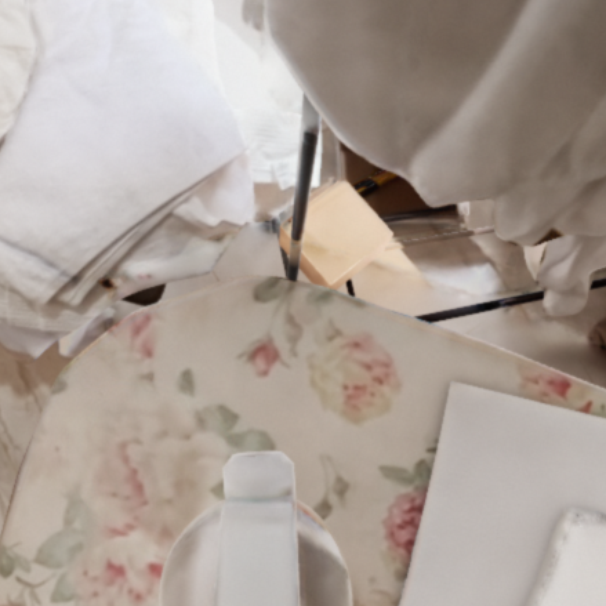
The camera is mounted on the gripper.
- distance from camera to the long black bar at x=304, y=152? Reply in plain English.
- About 23.0 inches from the camera.
- What is the Euclidean distance between the long black bar at x=304, y=152 and the spot at x=574, y=487? Reply in plain English.
- ~15.1 inches
- How much distance lies between the spot at x=124, y=167 and the spot at x=398, y=376, point to point? Reply in plain English.
- Close to 16.0 inches.
